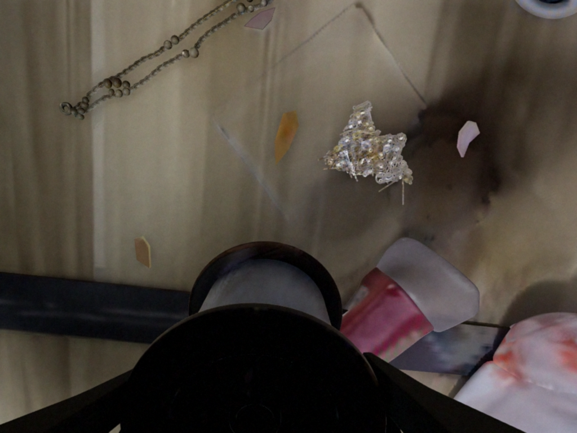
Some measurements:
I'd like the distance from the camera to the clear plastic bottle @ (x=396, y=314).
171 mm
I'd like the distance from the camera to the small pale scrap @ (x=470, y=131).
217 mm
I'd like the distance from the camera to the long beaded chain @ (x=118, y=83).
212 mm
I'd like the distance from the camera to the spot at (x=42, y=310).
248 mm
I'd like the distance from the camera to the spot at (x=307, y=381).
87 mm
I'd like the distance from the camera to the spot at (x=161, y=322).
248 mm
